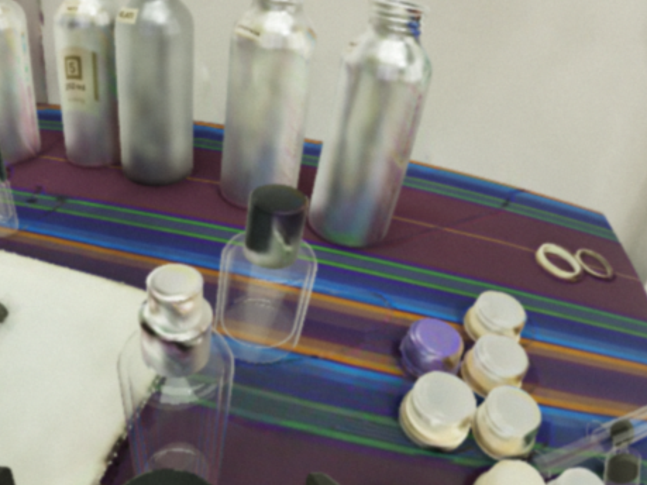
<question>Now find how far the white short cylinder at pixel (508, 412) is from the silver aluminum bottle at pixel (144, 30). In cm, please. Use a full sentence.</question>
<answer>As the crow flies, the silver aluminum bottle at pixel (144, 30) to the white short cylinder at pixel (508, 412) is 28.5 centimeters.</answer>
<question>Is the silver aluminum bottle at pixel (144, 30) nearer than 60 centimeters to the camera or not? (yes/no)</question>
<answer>yes</answer>
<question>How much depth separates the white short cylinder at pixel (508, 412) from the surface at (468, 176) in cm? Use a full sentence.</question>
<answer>The distance from the camera to the surface at (468, 176) exceeds that to the white short cylinder at pixel (508, 412) by 23.0 centimeters.</answer>
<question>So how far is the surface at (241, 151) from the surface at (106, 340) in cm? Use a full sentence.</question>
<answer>The surface at (106, 340) lies at a distance from the surface at (241, 151) of about 15.2 centimeters.</answer>
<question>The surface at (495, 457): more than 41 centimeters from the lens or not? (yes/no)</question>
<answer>no</answer>
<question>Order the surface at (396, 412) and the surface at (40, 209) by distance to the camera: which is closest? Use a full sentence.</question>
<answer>From the camera's viewpoint, the closer of the surface at (396, 412) and the surface at (40, 209) is the surface at (396, 412).</answer>
